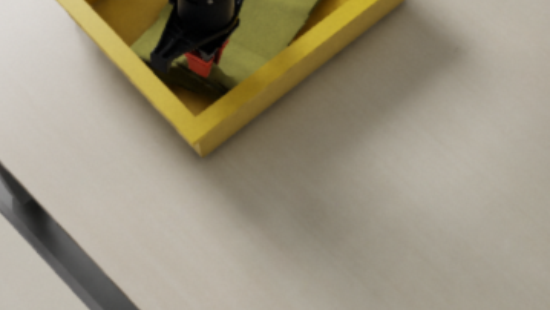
1. How far is point (325, 258) from me, looking through this camera? Measure in feet.
3.9 feet
2. Need depth of point (461, 194) from the camera. Measure in feet.
3.9 feet
3. Please verify whether the lens is less than 2 feet from point (181, 49). (yes/no)
no
4. Could you tell me how far apart point (520, 97) and point (377, 143) really are? Measure in feet.
0.6 feet
5. Tell me the distance from the viewpoint to point (77, 111). Measure in feet.
4.2 feet
